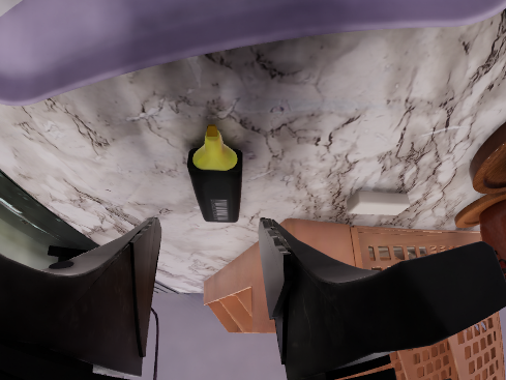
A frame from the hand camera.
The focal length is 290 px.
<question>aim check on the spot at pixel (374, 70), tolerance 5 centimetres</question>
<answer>Nope.</answer>
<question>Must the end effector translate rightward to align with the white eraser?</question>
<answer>Yep.</answer>
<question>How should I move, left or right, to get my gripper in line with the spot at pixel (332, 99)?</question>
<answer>Right.</answer>
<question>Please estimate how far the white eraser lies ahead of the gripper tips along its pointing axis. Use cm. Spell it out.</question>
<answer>Three centimetres.</answer>
